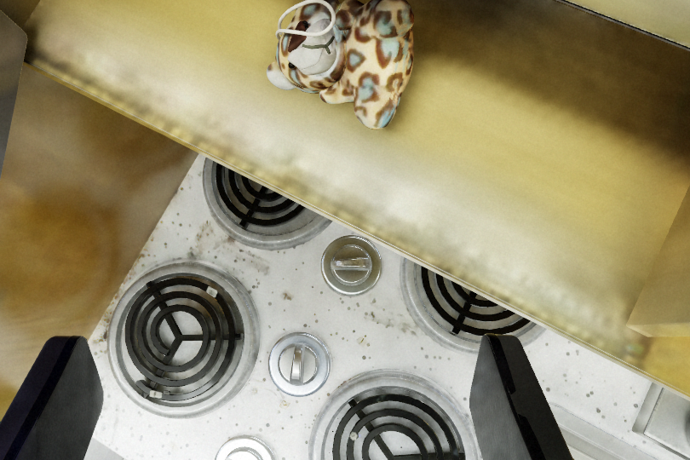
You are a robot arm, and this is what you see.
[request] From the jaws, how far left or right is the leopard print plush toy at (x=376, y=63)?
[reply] right: 31 millimeters
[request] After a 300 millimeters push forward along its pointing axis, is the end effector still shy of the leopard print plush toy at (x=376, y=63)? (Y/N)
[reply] N
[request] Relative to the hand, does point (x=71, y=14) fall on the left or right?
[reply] left
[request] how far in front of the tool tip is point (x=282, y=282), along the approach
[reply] 278 millimeters
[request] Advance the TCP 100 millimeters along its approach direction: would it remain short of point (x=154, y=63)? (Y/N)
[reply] Y
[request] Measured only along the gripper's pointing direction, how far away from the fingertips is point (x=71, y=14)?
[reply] 189 millimeters
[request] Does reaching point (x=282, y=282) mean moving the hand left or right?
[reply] left
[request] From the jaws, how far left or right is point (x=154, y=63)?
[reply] left: 69 millimeters
